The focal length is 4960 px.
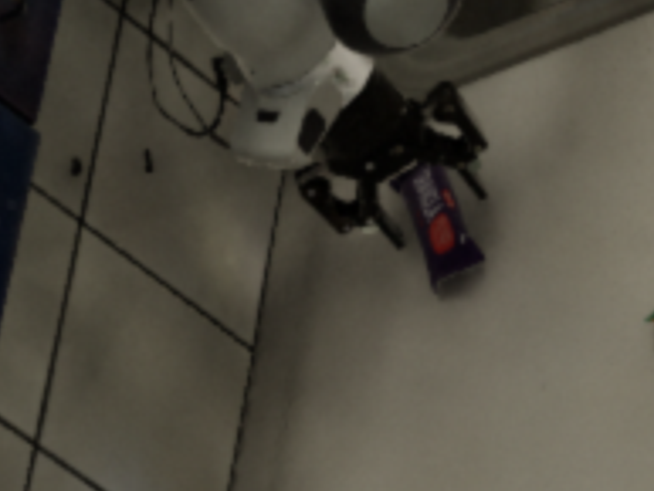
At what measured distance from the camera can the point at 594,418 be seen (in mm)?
3582

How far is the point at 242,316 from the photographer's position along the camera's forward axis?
389.7cm

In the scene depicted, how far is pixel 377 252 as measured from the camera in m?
3.858

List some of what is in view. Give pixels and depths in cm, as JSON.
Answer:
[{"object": "purple granola bar", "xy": [428, 184], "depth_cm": 382.7}]

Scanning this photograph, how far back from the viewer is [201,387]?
383.2 centimetres

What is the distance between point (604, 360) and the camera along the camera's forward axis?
11.837 feet

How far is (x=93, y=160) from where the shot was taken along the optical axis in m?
3.813

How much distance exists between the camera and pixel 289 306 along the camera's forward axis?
153.46 inches
